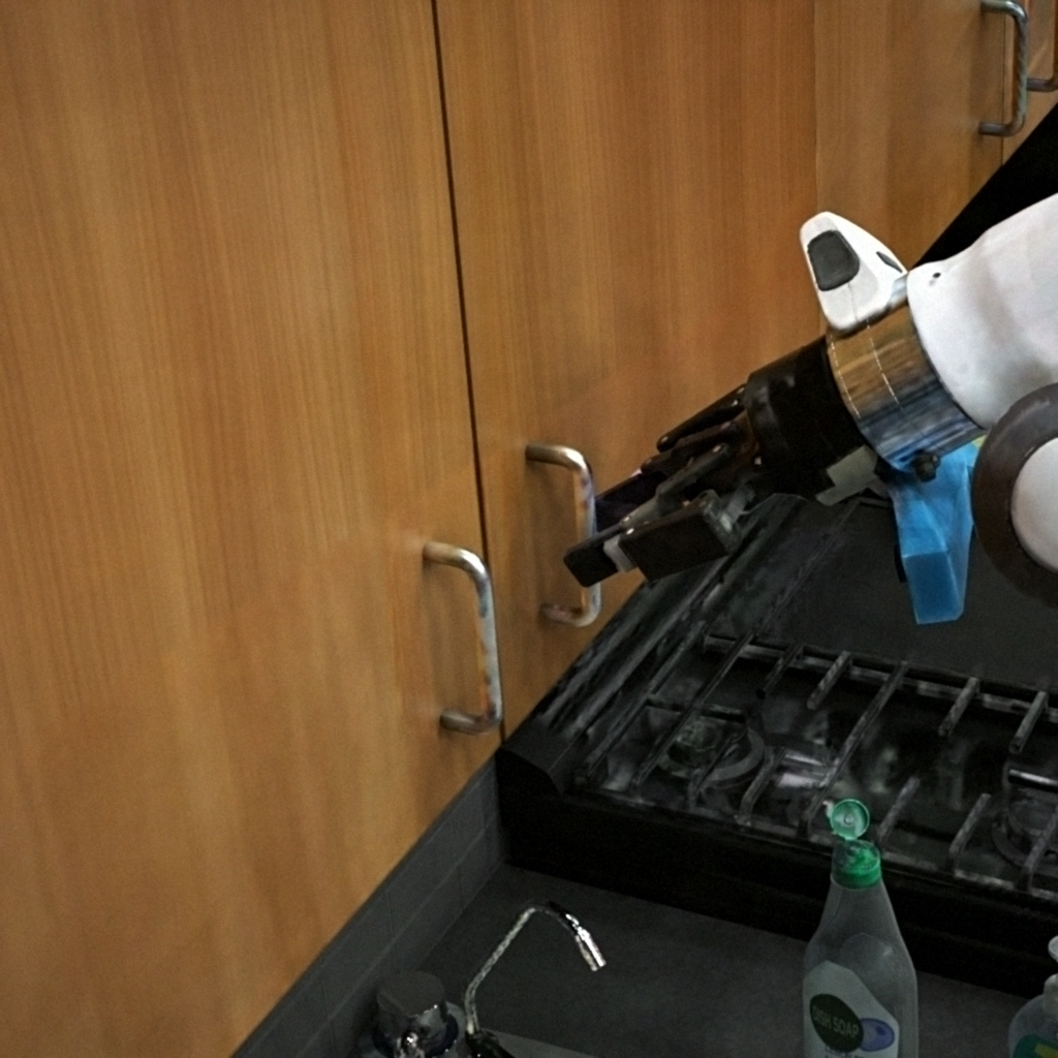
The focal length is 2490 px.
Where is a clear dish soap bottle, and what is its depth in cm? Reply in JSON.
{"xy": [868, 955], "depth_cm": 167.4}
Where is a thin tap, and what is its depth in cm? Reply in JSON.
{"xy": [498, 945], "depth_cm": 169.5}
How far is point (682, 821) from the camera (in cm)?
195.2
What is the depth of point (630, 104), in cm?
131.9
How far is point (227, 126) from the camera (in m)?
0.987
